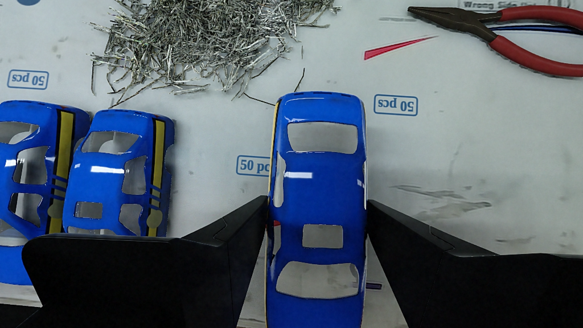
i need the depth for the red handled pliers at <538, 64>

14.8 cm from the camera.

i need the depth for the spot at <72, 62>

16.2 cm from the camera.

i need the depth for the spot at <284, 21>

15.3 cm from the camera.

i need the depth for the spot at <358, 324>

9.6 cm from the camera.

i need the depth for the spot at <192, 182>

15.5 cm from the camera.

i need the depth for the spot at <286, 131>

9.1 cm from the camera.

